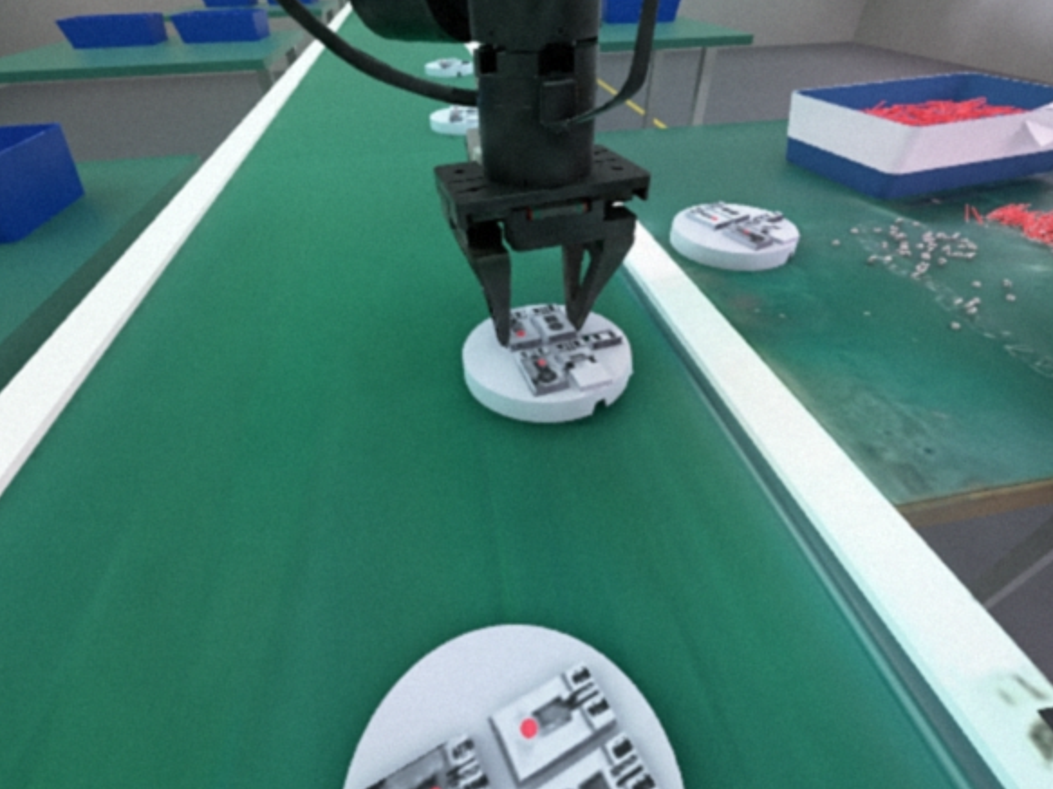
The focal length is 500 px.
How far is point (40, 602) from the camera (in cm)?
21.9
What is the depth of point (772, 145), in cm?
66.5
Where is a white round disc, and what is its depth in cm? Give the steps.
Pixel: (542, 383)
Edges: (464, 369), (631, 357)
Span in the image = √((631 - 464)² + (369 - 357)²) = 167 px
Real span ≈ 10.2 cm
Distance = focal length × real span / span in the image = 500 × 10.2 / 167 = 30.5 cm
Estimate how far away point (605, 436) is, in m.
0.286
